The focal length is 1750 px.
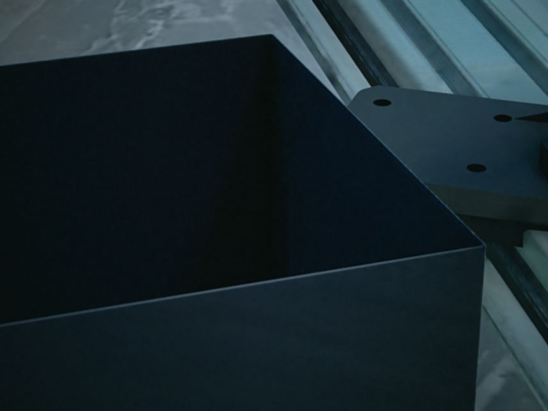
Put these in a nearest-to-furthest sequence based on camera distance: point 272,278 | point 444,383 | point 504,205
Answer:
point 444,383, point 272,278, point 504,205

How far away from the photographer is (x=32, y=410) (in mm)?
320

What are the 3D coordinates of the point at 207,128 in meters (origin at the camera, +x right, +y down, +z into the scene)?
(-0.017, -0.020, 0.449)

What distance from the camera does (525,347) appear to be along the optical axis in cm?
48.1

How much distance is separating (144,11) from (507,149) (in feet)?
0.626

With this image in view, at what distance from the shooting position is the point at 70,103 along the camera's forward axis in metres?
0.433

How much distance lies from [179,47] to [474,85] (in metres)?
0.203

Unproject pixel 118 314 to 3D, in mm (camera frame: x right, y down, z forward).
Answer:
(-28, 20, 317)

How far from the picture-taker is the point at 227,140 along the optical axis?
0.453 meters

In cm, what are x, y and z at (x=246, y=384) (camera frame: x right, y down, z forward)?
(-0.5, 3.4, 33.3)

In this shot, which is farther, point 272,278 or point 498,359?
point 272,278

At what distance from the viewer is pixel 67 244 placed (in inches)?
17.71

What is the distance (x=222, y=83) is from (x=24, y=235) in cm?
6.4

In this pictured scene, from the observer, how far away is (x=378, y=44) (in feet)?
2.184

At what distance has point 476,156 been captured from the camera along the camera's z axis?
53.3 cm

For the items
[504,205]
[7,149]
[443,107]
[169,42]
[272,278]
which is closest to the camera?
[7,149]

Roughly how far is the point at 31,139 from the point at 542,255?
0.157m

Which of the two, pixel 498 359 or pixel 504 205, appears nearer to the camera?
pixel 498 359

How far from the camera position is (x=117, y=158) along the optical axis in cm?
44.4

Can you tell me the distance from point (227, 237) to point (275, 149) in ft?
0.094

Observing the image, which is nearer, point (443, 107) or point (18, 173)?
point (18, 173)

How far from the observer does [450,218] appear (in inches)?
13.87
